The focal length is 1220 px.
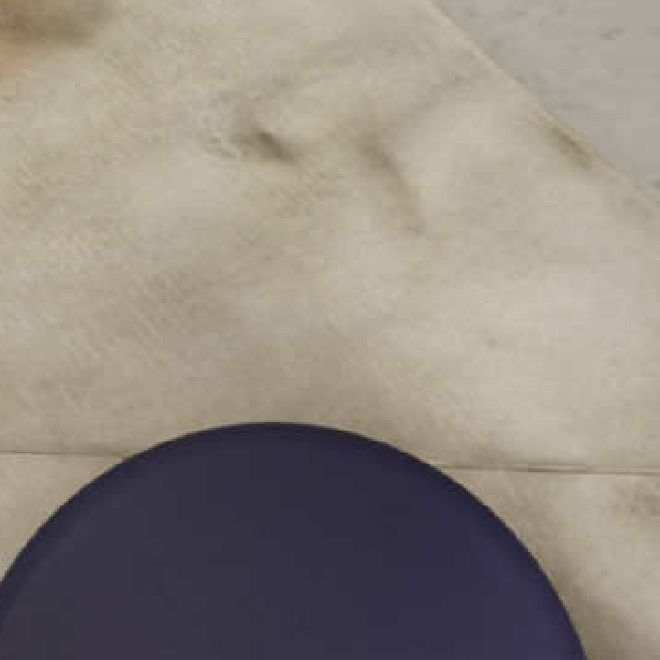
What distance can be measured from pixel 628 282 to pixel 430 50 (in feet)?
0.187

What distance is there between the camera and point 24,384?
0.670ft

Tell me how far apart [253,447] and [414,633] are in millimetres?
20

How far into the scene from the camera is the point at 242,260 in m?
0.214

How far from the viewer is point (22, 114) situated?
0.719 ft

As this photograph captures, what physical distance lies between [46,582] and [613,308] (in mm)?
140

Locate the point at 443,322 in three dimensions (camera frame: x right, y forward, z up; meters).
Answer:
(0.019, 0.214, 0.001)

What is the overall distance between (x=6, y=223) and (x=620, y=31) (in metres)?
0.124

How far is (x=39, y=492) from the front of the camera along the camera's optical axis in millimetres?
198

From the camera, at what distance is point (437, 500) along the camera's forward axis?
0.106 meters

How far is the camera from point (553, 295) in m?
0.218

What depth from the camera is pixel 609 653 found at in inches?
7.88

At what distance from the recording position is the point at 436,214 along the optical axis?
0.222m

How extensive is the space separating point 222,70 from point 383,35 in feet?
0.105

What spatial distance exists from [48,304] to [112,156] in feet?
0.101

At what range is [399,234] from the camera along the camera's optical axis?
0.219 m

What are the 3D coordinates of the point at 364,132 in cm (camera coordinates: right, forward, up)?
(0.6, 22.5, 3.7)

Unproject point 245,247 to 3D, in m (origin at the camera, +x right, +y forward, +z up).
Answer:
(-0.015, 0.215, 0.015)
